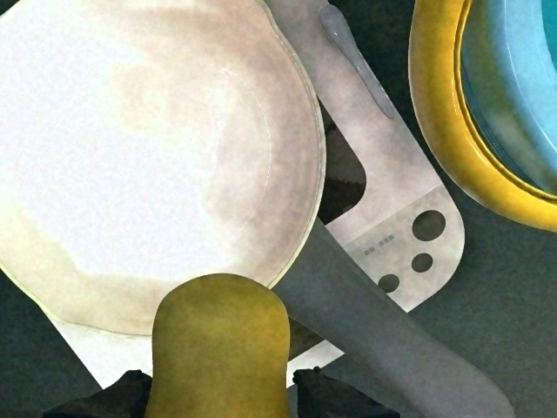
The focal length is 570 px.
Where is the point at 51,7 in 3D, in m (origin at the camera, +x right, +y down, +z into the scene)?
(-0.073, -0.065, 0.183)

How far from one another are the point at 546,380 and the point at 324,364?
10.5 centimetres

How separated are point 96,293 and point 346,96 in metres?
0.115

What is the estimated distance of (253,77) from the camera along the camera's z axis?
0.651ft

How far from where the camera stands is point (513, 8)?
108mm

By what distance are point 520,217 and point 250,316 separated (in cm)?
6.2

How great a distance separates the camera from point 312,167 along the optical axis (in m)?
0.192

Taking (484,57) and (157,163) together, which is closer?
(484,57)

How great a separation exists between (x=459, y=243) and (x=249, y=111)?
0.095 meters

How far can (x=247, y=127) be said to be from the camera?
0.663 ft

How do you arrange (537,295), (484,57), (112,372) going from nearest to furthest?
(484,57), (112,372), (537,295)

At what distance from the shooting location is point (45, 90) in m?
0.201

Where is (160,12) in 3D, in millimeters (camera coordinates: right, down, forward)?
(-40, -67, 194)

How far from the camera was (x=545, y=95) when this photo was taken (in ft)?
0.362

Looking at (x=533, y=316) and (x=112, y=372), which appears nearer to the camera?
(x=112, y=372)

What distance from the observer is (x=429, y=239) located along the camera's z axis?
0.710ft

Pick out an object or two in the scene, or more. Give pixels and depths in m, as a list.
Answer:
- grey-blue utensil [341, 39]: 0.193 m

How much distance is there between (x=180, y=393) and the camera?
0.112 meters
